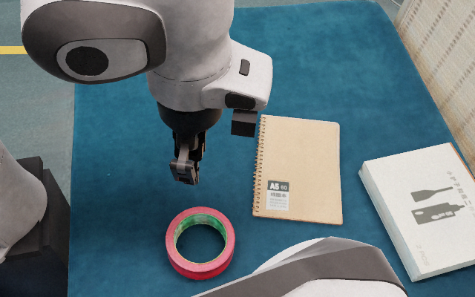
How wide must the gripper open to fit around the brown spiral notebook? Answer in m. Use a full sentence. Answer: The physical width of the brown spiral notebook comes out to 0.151 m.
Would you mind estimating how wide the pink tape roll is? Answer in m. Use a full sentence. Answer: A grasp on the pink tape roll requires a jaw opening of about 0.102 m.
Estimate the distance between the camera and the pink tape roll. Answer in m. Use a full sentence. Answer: The range from the camera to the pink tape roll is 0.666 m.
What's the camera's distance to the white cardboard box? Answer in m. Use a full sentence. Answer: Judging by eye, the white cardboard box is 0.711 m from the camera.
